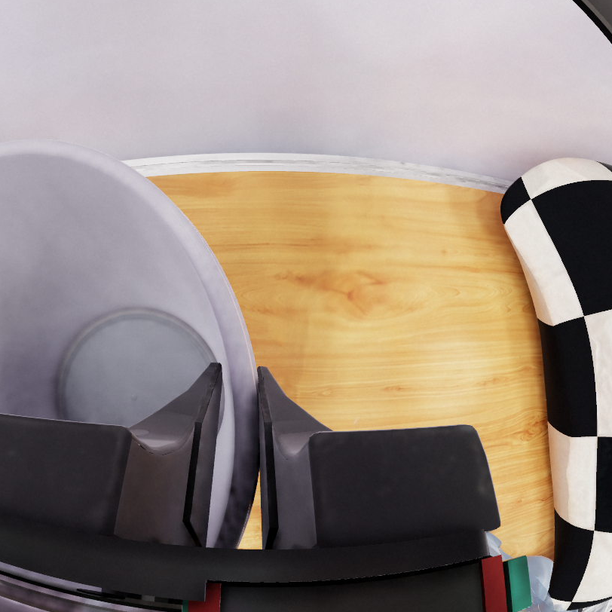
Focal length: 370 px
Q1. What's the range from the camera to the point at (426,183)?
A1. Around 464 millimeters.

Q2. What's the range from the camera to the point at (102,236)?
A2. Around 202 millimeters.

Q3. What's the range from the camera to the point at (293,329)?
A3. Around 403 millimeters.

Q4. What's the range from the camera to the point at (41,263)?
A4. Around 222 millimeters.

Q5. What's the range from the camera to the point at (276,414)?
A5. Around 92 millimeters.

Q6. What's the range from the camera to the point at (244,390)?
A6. Around 111 millimeters.

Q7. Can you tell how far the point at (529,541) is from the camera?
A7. Around 431 millimeters.

